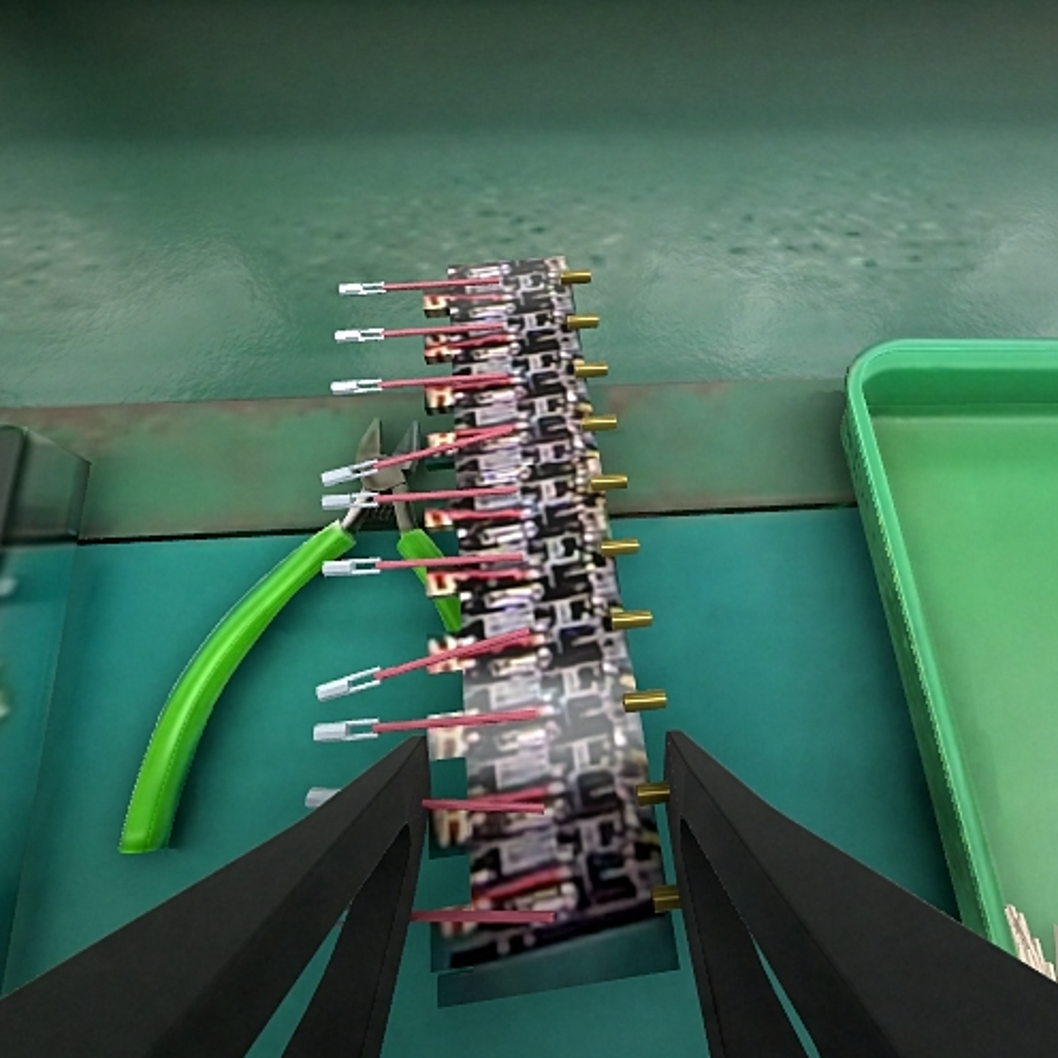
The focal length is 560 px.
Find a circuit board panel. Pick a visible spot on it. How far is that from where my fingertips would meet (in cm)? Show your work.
Where the fingertips would meet: at (547, 761), depth ≈ 10.6 cm
Circuit board panel: at (559, 690), depth ≈ 11.2 cm
Forward = object depth - fingertip depth = 11.2 - 10.6 = 0.6 cm
Right of the fingertips ≈ 0.2 cm
Down from the fingertips ≈ -1.1 cm
Distance = √(forward² + right² + down²) = √(0.6² + 0.2² + (-1.1)²) = 1.3 cm
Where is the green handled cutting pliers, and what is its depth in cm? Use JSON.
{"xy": [152, 807], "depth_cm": 13.0}
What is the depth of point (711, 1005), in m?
0.078
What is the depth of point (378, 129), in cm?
26.6
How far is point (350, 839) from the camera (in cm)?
6.9
